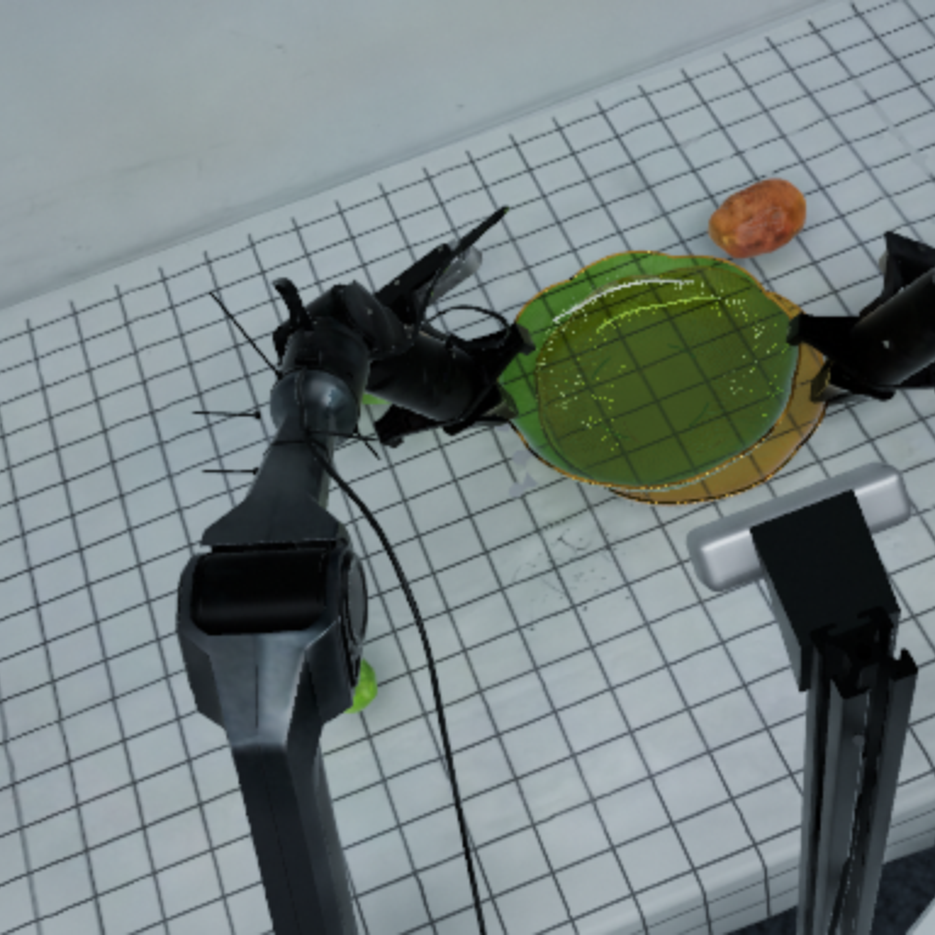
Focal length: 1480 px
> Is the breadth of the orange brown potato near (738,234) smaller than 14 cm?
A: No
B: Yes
B
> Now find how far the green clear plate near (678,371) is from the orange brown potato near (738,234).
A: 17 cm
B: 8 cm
A
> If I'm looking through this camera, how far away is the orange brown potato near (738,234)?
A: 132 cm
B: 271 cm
A
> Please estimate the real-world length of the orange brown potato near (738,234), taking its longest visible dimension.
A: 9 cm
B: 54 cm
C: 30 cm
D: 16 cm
A
